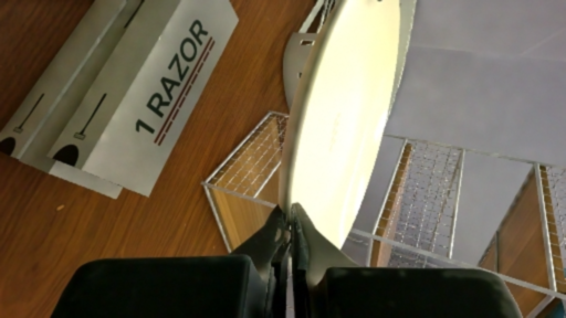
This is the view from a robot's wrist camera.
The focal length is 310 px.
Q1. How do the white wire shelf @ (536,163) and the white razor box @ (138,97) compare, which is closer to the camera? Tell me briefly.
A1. Looks like the white razor box.

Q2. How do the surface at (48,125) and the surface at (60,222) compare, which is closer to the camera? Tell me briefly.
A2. Looks like the surface at (48,125).

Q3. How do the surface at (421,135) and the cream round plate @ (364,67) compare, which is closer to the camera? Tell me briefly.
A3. Looks like the cream round plate @ (364,67).

